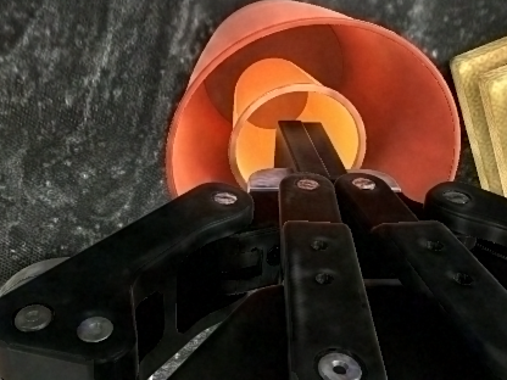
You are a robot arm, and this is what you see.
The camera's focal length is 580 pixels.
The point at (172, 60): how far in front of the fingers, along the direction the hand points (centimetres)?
5.9
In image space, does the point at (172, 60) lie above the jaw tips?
yes
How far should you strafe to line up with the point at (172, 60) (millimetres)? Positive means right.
-38
